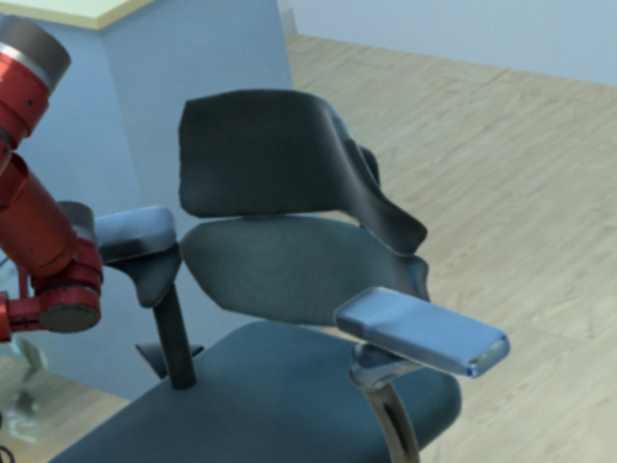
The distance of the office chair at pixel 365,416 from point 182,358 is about thirty-one centimetres.
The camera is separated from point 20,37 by two hundred thirteen centimetres.
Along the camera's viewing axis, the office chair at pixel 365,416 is two hundred eighty-one centimetres out.
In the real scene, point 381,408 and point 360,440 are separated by seventeen centimetres, point to point.
